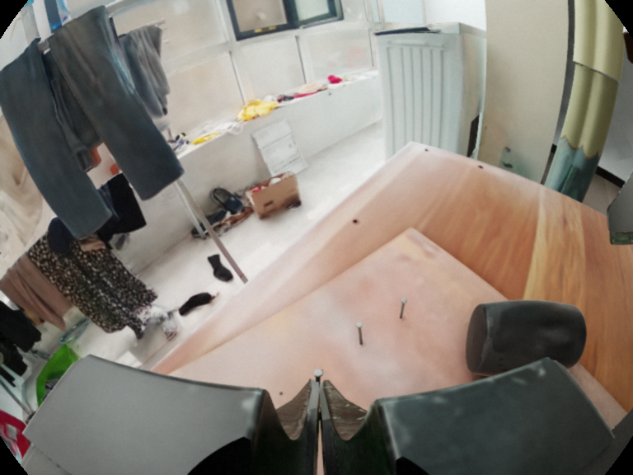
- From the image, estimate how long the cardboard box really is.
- 30 cm
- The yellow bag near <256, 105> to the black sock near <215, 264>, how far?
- 112 cm
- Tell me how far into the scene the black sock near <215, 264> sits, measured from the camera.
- 130 cm
